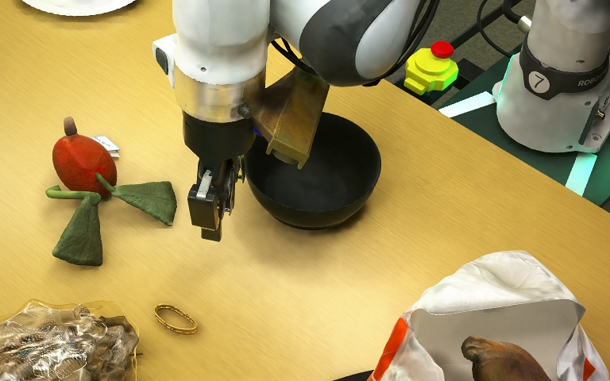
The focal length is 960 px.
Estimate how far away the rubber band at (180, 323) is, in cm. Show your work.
Physical size ≈ 5.6 cm
Edges: (154, 306), (195, 333)
Size in the image = √((195 − 154)² + (333 − 306)²) = 49 px
Distance from the camera = focal length × physical size ÷ size in the image = 960 × 5.6 ÷ 49 = 109.7 cm
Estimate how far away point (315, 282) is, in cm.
113.6
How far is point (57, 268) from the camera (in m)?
1.130
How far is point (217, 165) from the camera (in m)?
0.959
